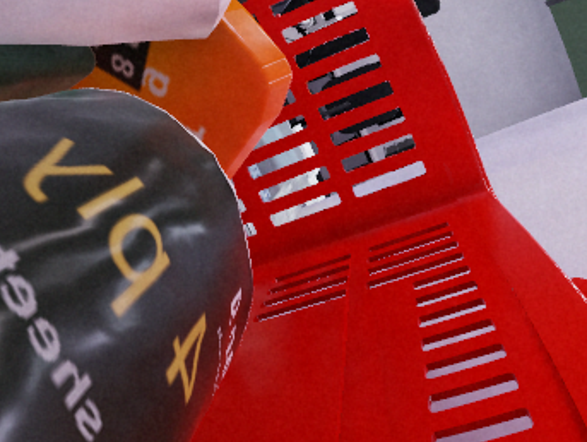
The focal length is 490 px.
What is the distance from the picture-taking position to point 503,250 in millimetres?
178

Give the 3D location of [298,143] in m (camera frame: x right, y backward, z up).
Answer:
(0.003, -0.266, 0.042)

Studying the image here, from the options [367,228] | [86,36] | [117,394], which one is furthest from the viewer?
[367,228]

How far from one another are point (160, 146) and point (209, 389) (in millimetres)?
49

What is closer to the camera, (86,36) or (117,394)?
(117,394)

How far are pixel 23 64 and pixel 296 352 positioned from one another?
0.125m

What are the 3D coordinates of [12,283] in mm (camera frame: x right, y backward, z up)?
(-30, -46, -6)

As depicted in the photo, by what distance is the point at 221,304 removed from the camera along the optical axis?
94 mm

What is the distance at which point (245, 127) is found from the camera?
17.4cm

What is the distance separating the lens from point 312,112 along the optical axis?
0.857 ft

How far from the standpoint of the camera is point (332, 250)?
0.256m

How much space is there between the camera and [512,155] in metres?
0.633

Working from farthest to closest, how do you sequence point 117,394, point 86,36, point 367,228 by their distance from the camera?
point 367,228, point 86,36, point 117,394

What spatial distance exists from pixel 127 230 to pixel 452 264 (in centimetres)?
14.6

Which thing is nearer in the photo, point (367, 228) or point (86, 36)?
point (86, 36)

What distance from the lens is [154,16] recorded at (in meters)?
0.131

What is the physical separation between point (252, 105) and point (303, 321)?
0.272 ft

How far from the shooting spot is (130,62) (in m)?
0.182

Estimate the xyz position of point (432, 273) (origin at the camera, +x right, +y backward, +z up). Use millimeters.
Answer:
(54, -185, -20)

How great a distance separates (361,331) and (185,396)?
0.324ft

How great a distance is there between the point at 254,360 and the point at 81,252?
120 millimetres

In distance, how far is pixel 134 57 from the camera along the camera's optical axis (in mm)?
180
